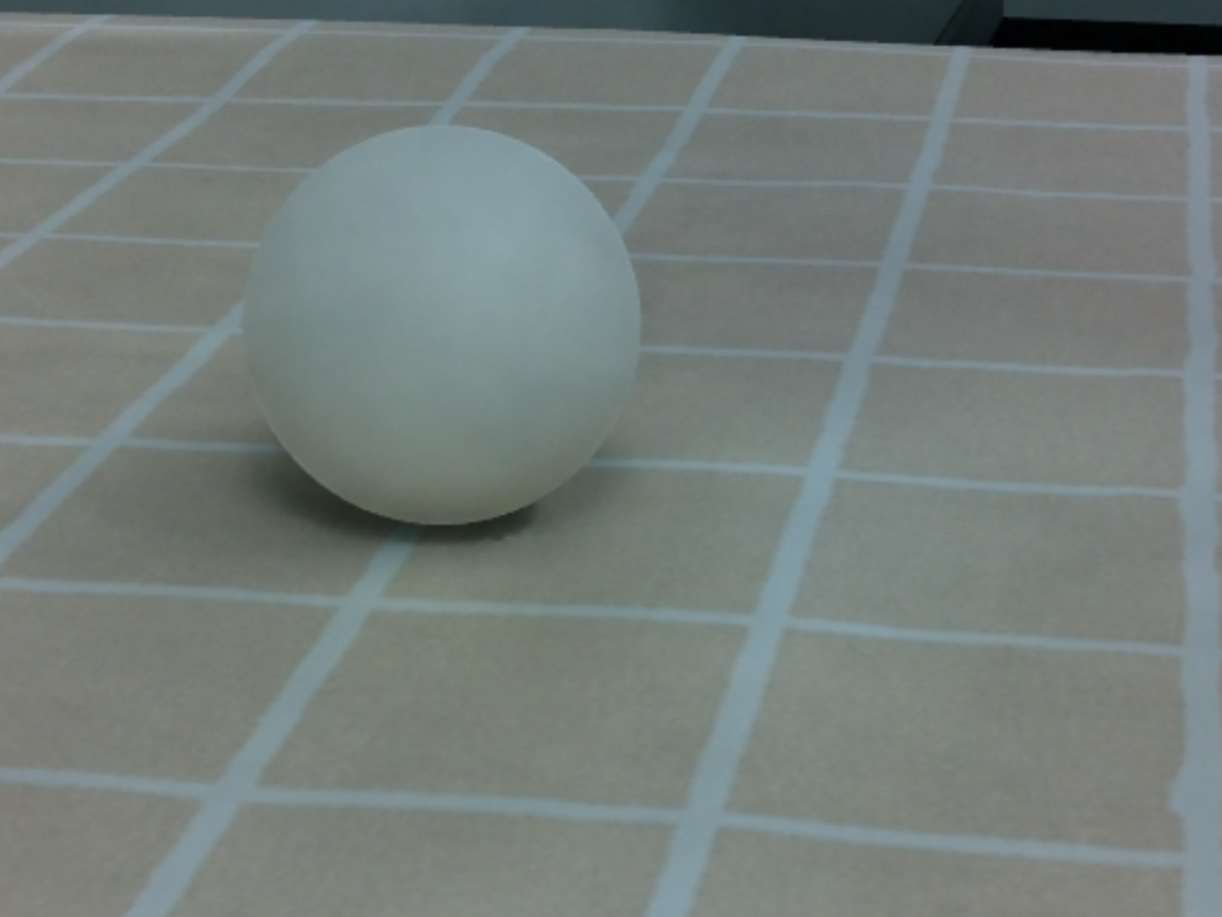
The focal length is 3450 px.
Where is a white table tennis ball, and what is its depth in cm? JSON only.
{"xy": [424, 398], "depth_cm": 33.0}
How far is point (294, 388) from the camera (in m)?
0.34
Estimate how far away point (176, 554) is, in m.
0.34
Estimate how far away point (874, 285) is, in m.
0.45
